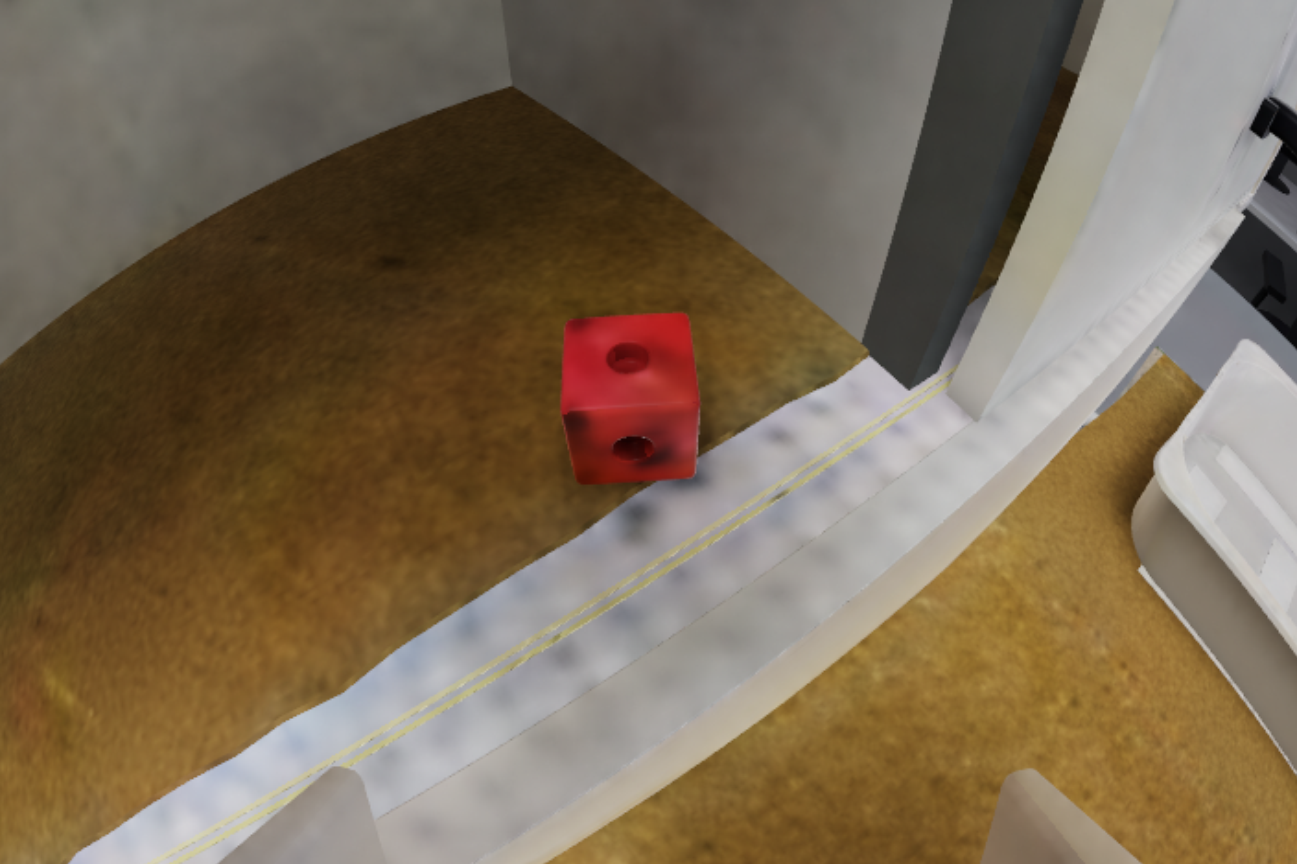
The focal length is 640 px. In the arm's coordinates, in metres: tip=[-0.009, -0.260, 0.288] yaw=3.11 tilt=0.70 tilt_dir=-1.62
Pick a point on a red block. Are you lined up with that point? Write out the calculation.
Red block: at (636, 400)
Going straight down, the gripper lands at: (680, 840)
Offset right in the image ≈ -0.011 m
Offset up in the image ≈ 0.099 m
Image right, in the arm's axes = (cos(yaw), sin(yaw)) = (cos(3.11), sin(3.11)) = (-1.000, 0.032)
Image up, in the arm's axes = (-sin(yaw), cos(yaw)) = (-0.032, -1.000)
Move = offset right × image right + offset up × image up = -0.011 × (-1.000, 0.032) + 0.099 × (-0.032, -1.000) = (0.008, -0.099) m
New position = tip + move = (-0.009, -0.260) + (0.008, -0.099) = (-0.001, -0.359) m
Length of the move = √(0.008² + (-0.099)²) = 0.099 m
Lined up (within 0.02 m)? 0.099 ≥ 0.02, so no
